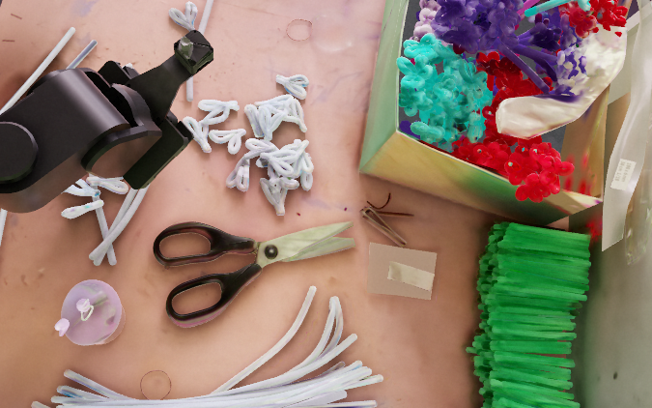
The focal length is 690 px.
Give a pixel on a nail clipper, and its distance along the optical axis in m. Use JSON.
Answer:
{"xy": [386, 228], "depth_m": 0.762}

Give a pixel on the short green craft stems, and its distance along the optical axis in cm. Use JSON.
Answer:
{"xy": [538, 286], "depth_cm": 74.3}

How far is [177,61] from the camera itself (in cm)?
59.2

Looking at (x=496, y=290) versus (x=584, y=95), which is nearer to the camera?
(x=584, y=95)

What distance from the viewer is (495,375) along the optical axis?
0.72 meters

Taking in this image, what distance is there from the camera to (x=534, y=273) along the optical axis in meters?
0.74

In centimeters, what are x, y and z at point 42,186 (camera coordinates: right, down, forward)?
(-20.6, -1.3, 49.2)

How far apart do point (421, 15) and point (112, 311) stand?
0.41m

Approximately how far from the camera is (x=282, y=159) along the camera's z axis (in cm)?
74.4

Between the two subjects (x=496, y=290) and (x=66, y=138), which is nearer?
(x=66, y=138)

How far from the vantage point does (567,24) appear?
67.3 centimetres

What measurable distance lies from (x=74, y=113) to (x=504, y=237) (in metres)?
0.46

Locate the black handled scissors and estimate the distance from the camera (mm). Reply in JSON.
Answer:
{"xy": [306, 247], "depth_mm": 736}

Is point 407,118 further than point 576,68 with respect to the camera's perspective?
Yes

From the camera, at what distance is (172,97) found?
0.59 metres

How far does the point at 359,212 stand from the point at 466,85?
181 millimetres

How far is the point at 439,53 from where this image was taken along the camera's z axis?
66.0 cm

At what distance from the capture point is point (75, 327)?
59.1 cm

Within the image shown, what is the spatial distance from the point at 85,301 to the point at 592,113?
0.53 meters

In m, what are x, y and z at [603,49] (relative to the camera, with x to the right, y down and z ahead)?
(0.271, -0.151, 0.695)
